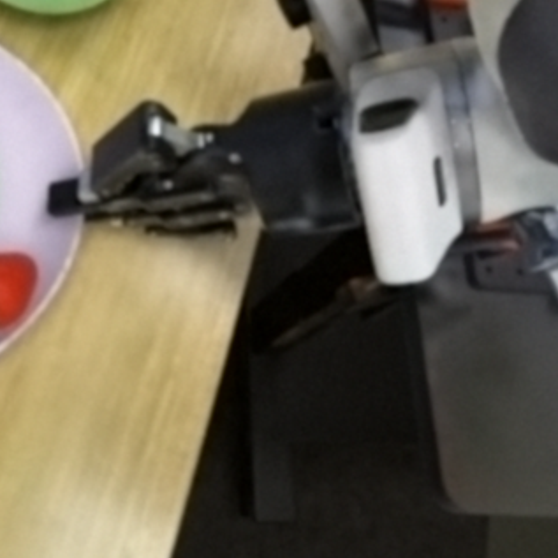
- farther one between pixel <500, 315> and pixel <64, 439>: Pixel <500, 315>
- pixel <548, 497> observed depth: 51 centimetres
- farther of pixel <67, 328> and pixel <396, 256>: Pixel <67, 328>
- depth to pixel <400, 118>: 28 centimetres
- pixel <488, 407> z distance from camera: 51 centimetres
